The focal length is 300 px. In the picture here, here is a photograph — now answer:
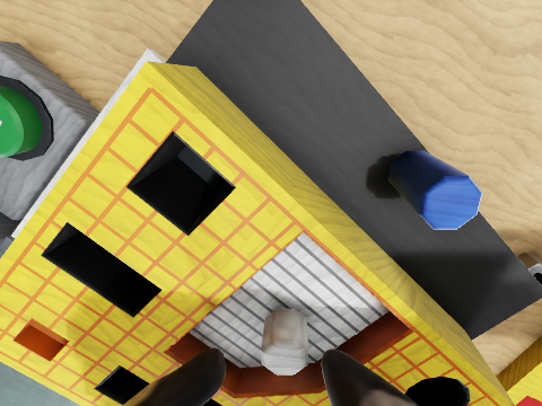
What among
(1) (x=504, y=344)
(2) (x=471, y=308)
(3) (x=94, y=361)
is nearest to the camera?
(3) (x=94, y=361)

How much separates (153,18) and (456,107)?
14.6 centimetres

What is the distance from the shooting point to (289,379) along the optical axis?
0.109m

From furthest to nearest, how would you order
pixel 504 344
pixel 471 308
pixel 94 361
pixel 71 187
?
pixel 504 344 > pixel 471 308 > pixel 94 361 > pixel 71 187

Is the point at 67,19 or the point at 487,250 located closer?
the point at 487,250

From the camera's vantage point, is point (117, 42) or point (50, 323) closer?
point (50, 323)

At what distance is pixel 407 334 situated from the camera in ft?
0.302

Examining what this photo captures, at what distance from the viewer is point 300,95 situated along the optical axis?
0.102m

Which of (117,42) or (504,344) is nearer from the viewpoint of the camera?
(117,42)

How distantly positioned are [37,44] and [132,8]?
0.048 meters

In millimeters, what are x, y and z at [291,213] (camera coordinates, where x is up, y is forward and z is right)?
(-3, 79, 6)

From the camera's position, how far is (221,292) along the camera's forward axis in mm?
90

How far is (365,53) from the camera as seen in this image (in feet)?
0.446

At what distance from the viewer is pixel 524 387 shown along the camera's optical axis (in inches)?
7.48

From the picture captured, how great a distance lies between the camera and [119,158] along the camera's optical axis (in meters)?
0.077

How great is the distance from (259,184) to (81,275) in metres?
0.061

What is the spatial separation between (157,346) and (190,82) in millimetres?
81

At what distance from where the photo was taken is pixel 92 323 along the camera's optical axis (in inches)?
3.86

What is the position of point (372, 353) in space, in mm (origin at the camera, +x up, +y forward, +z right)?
(-49, 97, 33)

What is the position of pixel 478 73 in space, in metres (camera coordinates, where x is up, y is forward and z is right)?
(0.060, 0.135, 0.096)

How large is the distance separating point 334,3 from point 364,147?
7.0 cm

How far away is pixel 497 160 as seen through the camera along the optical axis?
14.9 cm

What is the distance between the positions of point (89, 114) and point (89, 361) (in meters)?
0.103
